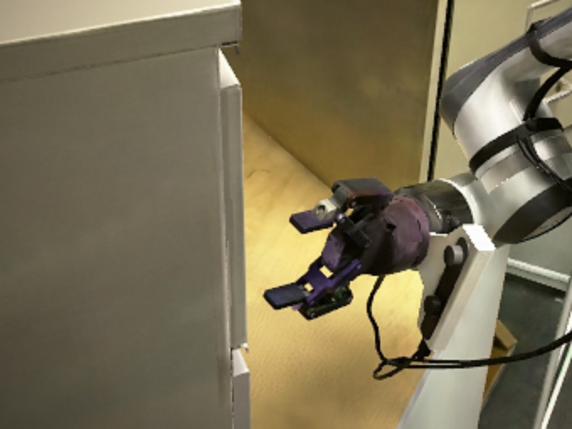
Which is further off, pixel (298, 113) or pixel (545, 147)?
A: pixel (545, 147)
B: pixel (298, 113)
B
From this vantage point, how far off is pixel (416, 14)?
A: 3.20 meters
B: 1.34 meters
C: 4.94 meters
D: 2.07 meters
B
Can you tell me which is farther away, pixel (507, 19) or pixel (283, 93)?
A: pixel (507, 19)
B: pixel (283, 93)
B
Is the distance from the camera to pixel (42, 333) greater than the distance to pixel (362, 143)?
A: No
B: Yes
A
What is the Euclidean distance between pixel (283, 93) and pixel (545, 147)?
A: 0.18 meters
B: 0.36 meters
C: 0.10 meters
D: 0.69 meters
D
